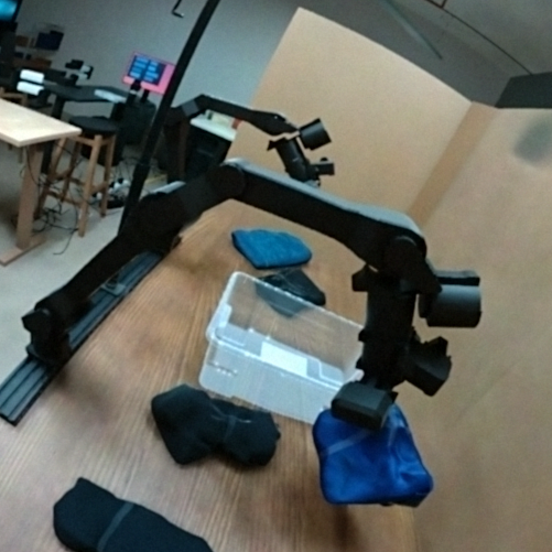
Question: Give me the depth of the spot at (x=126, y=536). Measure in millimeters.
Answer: 341 millimetres

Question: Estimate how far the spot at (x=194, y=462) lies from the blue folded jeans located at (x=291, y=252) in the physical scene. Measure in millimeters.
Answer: 894 millimetres

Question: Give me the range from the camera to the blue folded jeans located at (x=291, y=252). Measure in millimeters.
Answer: 1308 millimetres

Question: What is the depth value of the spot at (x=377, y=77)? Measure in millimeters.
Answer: 1201 millimetres

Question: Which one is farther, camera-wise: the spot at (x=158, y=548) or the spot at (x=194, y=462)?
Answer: the spot at (x=194, y=462)

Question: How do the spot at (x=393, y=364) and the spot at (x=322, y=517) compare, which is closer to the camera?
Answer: the spot at (x=393, y=364)

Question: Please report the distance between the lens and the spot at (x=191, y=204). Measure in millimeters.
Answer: 351 millimetres

